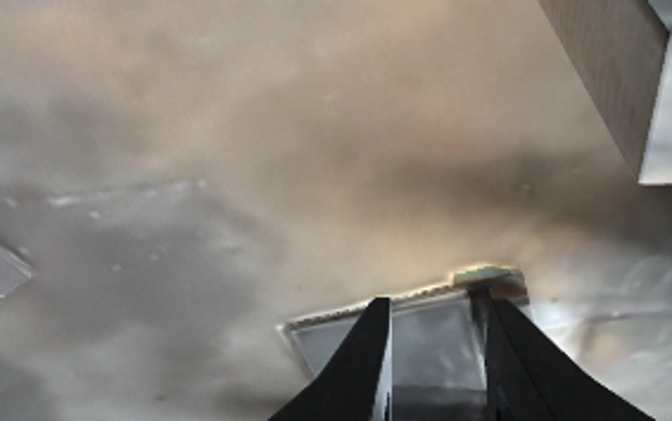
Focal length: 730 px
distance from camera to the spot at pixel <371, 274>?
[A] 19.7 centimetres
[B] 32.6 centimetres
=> B
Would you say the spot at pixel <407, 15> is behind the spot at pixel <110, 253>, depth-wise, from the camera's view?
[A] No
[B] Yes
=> A
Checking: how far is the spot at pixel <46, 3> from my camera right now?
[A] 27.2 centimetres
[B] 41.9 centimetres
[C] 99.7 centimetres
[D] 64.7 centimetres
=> A
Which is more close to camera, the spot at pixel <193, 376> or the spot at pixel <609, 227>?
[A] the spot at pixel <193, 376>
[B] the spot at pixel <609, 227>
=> B
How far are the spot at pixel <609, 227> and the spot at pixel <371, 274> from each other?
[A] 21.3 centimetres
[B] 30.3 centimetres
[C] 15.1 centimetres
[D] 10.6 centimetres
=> D
